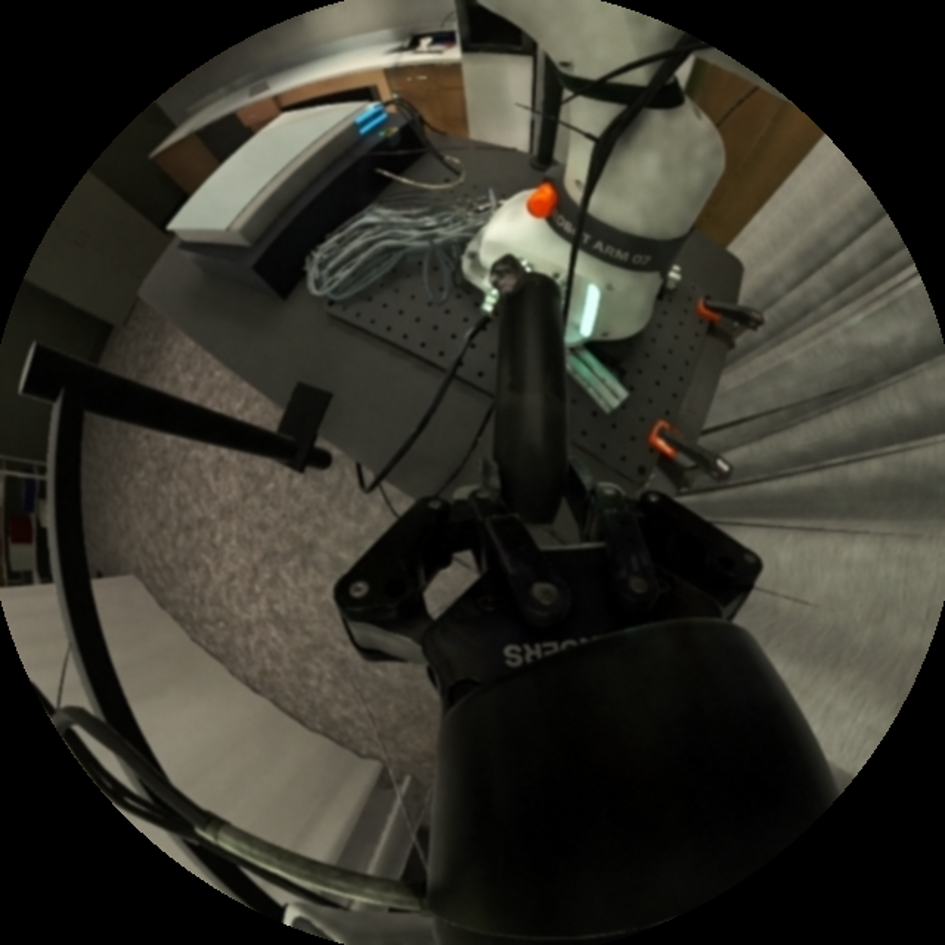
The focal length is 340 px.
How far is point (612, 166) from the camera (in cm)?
13.4
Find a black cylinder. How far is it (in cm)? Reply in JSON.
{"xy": [544, 473], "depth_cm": 14.7}
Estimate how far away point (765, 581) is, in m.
0.43
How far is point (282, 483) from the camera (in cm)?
141.3
